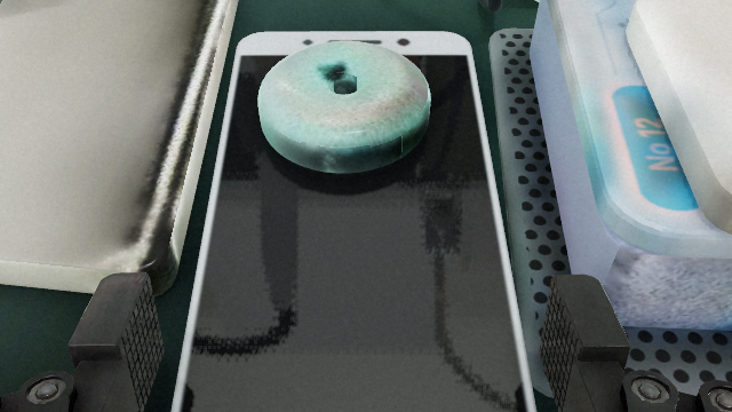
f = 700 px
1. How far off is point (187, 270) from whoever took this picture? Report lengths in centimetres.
~16.0 cm
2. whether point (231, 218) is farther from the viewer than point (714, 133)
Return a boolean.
True
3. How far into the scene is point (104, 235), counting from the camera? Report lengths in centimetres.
~15.2 cm
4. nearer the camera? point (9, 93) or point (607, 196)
Point (607, 196)
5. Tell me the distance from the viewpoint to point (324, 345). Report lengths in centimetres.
~13.6 cm
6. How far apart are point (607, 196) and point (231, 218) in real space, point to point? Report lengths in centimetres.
~8.0 cm
